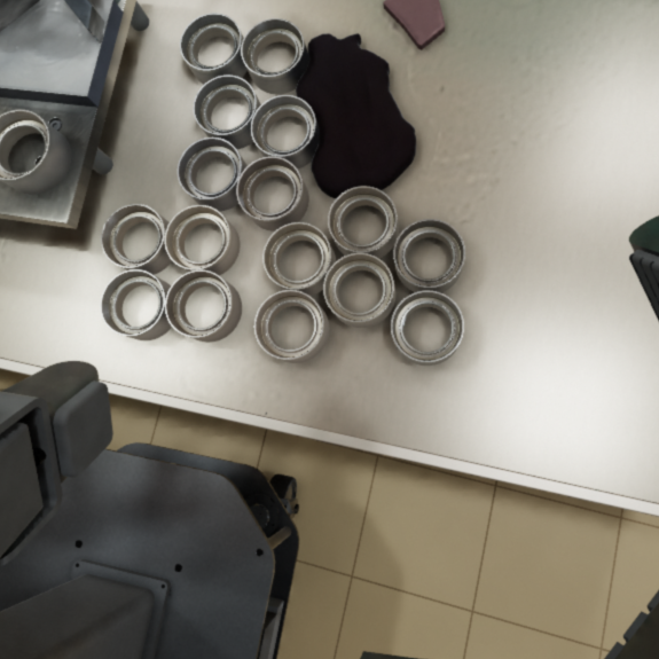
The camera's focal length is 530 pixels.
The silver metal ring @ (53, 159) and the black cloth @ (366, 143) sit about 30.2 cm from each other.
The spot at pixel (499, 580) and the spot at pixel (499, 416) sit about 87.4 cm from each other.
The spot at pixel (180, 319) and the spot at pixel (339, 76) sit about 31.3 cm from each other.
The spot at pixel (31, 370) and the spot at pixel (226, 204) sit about 27.3 cm from each other.
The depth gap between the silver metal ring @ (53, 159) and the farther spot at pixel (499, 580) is 67.2 cm.
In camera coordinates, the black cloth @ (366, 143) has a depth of 56.5 cm.
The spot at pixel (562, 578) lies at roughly 117.0 cm from the camera.
